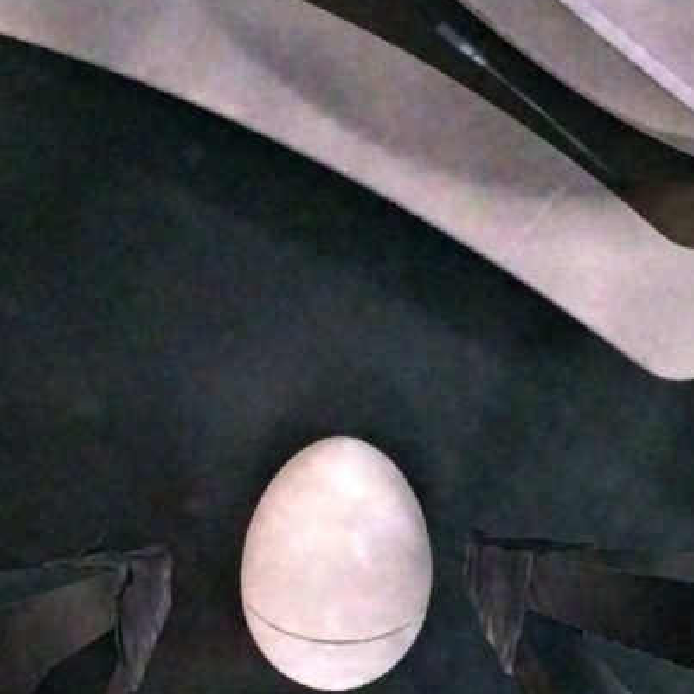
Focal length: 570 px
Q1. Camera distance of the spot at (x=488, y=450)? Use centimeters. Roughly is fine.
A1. The camera is 12 cm from the spot at (x=488, y=450).

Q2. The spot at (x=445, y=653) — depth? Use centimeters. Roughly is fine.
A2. That's 14 cm.

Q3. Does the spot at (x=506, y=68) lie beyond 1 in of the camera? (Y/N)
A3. Y

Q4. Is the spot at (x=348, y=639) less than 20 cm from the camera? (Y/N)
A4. Y

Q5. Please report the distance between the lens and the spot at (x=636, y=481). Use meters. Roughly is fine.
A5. Its depth is about 0.13 m.

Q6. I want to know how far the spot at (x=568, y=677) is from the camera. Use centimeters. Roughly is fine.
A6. 7 cm or so.

